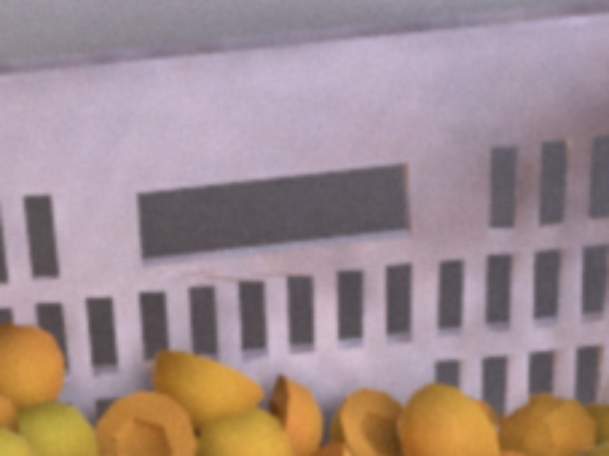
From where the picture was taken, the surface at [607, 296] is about 18 inches away.
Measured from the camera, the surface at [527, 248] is 18 inches away.
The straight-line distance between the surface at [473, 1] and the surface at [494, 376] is 31 inches.
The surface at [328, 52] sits 16 inches from the camera.
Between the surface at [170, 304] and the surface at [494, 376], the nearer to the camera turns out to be the surface at [170, 304].
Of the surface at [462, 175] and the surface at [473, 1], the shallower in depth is the surface at [462, 175].
